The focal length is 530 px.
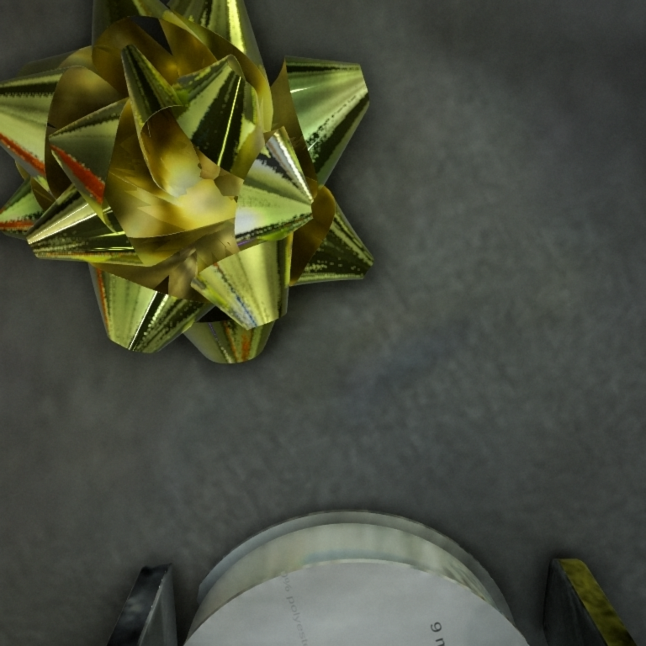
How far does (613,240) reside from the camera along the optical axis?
11.2 centimetres

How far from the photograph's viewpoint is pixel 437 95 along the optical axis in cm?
10.7

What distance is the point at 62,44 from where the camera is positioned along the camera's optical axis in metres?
0.105

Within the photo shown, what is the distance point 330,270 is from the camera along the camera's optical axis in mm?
96

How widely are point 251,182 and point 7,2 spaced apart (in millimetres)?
69

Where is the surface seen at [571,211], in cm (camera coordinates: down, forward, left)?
(-2.3, 11.0, -5.1)

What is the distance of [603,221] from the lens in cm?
11.1

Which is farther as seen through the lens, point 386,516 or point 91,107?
point 386,516

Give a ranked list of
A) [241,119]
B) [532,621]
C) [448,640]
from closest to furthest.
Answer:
[241,119] → [448,640] → [532,621]

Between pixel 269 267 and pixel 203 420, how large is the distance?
4.9 cm

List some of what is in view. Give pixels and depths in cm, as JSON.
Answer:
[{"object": "gold gift bow", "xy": [245, 173], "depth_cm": 8.4}]

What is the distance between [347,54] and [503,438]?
88mm

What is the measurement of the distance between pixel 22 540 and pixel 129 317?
66mm

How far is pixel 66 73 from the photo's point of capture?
3.60 inches

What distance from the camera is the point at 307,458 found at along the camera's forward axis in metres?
0.120

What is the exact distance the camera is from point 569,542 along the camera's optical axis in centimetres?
12.4

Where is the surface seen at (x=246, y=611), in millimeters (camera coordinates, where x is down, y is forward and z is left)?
(56, 104, 15)

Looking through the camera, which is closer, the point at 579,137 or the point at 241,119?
the point at 241,119
